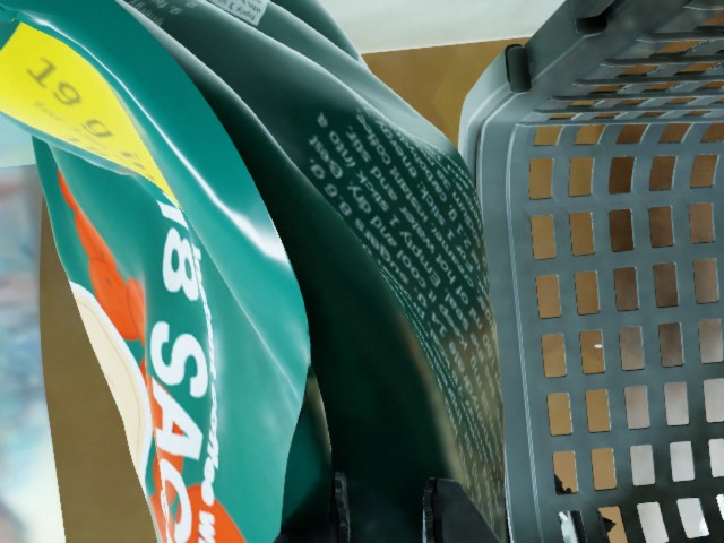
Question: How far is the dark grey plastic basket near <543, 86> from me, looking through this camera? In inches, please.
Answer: 13.4 in

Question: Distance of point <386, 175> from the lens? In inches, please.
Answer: 5.2 in

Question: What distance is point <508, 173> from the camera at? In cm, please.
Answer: 47.8 cm

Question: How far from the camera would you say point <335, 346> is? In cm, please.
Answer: 9.1 cm

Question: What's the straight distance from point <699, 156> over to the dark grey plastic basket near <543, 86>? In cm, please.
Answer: 52.9 cm

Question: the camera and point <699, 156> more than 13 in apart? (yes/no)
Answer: Yes

